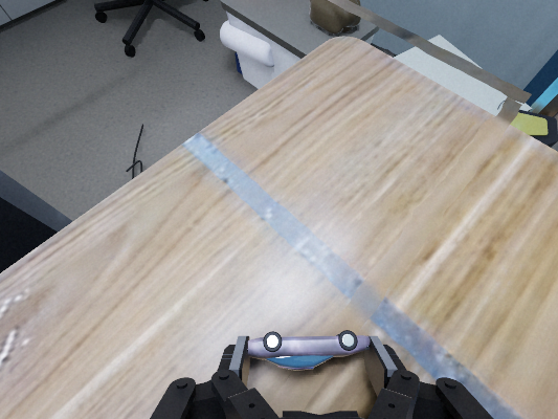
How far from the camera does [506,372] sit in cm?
19.5

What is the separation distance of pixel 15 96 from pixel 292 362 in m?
1.95

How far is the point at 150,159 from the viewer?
133.9cm

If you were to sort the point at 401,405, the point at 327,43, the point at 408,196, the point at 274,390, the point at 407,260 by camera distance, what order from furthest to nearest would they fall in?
the point at 327,43 → the point at 408,196 → the point at 407,260 → the point at 274,390 → the point at 401,405

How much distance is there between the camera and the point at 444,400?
136mm

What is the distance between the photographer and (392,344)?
20.3 centimetres

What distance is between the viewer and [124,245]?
0.24 m

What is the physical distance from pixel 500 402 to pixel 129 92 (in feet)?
5.66

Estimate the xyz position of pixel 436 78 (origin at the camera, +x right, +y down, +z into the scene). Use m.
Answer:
(0.578, -0.483, 1.143)

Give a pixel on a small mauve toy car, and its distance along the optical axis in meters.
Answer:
[292,354], 0.177 meters

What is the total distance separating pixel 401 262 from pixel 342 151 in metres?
0.11

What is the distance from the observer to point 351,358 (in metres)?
0.20

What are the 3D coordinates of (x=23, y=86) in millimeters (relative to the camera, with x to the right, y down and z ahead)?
(-1249, -603, 1550)

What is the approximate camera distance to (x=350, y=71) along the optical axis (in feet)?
1.05

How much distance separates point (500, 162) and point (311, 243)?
18.1 centimetres

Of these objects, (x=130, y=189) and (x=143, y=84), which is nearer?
(x=130, y=189)

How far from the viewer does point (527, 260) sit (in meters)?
0.23

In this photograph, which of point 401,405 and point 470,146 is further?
point 470,146
